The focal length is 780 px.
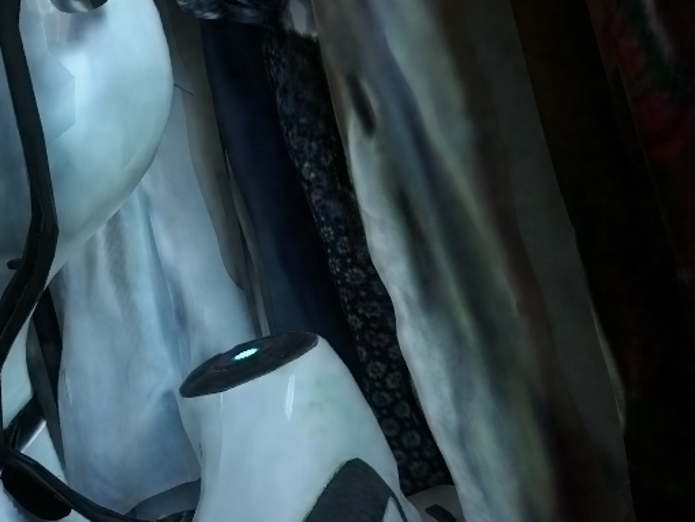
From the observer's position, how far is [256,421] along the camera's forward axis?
324 mm

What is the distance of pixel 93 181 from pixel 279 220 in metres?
0.233

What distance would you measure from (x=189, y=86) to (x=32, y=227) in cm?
29.6

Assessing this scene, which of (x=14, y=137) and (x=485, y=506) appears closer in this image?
(x=14, y=137)

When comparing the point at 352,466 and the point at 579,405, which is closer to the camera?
the point at 352,466

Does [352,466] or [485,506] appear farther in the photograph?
[485,506]

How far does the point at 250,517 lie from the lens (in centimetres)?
29.4

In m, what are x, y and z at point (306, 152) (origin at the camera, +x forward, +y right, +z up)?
(0.459, -0.024, 0.064)

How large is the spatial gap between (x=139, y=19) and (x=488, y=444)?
278mm

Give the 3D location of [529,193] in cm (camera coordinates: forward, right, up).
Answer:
(49.6, 11.6, 4.3)

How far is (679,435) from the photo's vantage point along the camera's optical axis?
0.435m

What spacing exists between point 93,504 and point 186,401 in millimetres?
59

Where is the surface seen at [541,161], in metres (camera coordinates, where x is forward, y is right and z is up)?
(0.511, 0.128, 0.065)

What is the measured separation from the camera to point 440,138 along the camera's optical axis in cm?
41.5

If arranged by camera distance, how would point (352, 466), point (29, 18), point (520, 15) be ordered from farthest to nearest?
point (520, 15) > point (352, 466) > point (29, 18)

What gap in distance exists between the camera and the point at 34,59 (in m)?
0.212

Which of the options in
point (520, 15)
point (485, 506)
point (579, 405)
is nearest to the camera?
point (485, 506)

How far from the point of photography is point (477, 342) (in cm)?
42.2

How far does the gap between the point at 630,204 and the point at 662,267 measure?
0.273 ft

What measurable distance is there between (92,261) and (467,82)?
23.5 cm

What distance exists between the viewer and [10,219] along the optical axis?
22.9 centimetres

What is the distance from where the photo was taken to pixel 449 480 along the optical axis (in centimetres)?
46.8

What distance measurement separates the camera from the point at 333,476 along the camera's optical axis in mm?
322
